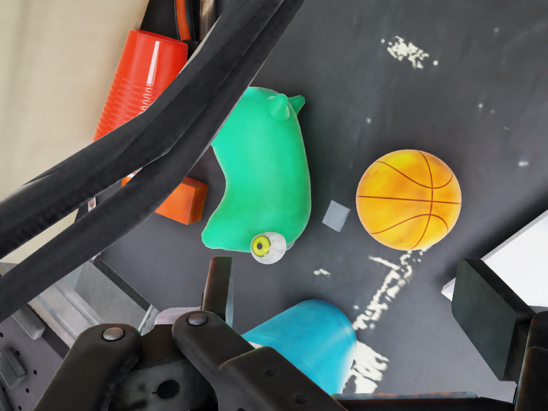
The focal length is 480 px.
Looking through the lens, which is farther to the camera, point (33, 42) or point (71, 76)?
point (71, 76)

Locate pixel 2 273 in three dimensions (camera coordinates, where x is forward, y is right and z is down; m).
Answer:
(0.455, -0.255, 0.064)

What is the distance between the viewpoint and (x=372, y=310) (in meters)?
0.360

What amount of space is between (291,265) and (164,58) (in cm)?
18.2

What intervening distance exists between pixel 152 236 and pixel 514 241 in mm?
301

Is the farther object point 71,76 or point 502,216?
point 71,76

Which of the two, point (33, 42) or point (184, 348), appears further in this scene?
point (33, 42)

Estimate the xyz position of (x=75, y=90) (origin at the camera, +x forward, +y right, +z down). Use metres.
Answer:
(0.372, -0.153, -0.088)

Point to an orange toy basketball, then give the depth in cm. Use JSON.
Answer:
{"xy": [407, 195], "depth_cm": 27.3}

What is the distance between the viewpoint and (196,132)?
7.1cm

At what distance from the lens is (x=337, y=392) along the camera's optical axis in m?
0.302

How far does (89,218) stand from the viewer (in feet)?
0.215

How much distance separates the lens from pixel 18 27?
1.095 ft

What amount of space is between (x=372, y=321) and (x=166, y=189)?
31.7 cm

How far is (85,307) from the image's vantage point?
0.469m

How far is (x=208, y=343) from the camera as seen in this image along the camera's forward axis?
10.7 cm

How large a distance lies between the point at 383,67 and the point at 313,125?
6.4 cm

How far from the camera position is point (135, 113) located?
13.72 inches

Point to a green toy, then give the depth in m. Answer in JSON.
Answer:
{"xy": [249, 211], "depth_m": 0.322}
